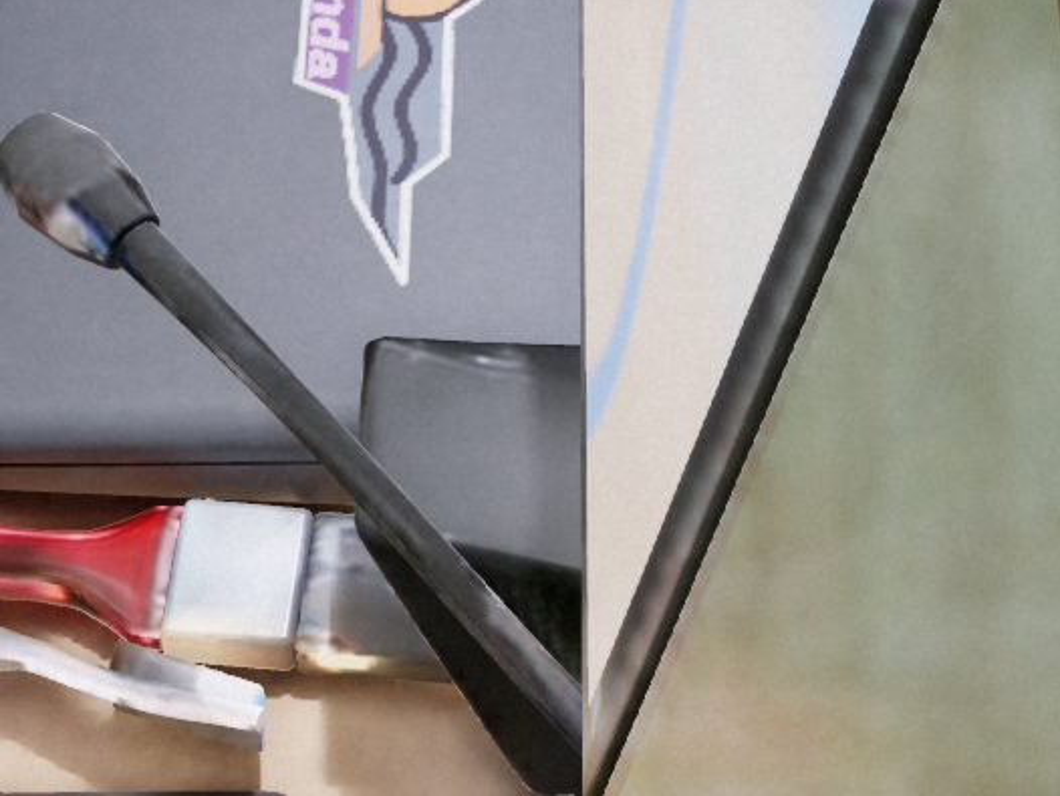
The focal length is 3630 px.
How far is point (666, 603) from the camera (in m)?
0.596
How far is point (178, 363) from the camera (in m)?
0.798
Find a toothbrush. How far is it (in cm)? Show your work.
Pixel: (158, 678)
Endpoints: (125, 713), (145, 646)
Span in the image = √((145 - 125)² + (713 - 646)²) = 70 px
True span ≈ 1.5 cm
Depth = focal length · true span / span in the image = 3630 · 1.5 / 70 = 77.8 cm
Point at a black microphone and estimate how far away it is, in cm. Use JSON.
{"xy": [105, 232], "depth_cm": 71.5}
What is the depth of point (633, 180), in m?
0.658
